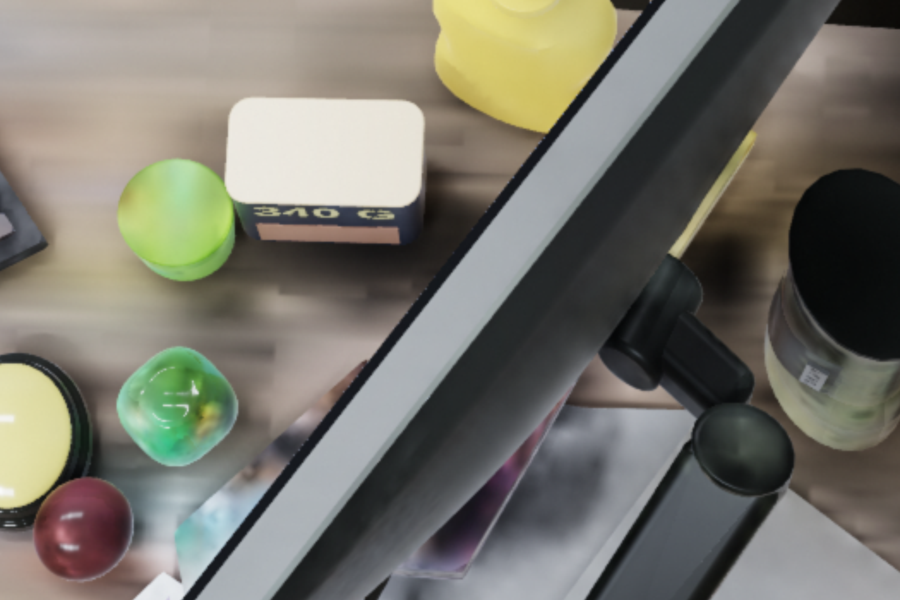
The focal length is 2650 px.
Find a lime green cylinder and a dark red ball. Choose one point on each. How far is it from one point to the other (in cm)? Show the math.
Lime green cylinder: pixel (160, 228), depth ≈ 142.6 cm
Dark red ball: pixel (72, 535), depth ≈ 141.3 cm
Gap across the image ≈ 17.1 cm
Depth gap = 142.6 - 141.3 = 1.3 cm
Straight-line distance = √(gap across the image² + depth gap²) = √(17.1² + 1.3²) = 17.1 cm
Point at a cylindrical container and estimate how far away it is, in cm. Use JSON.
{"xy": [863, 355], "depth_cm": 120.0}
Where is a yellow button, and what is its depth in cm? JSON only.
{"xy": [12, 448], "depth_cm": 143.4}
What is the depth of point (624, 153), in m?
0.965
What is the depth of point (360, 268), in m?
1.458
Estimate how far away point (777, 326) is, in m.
1.261
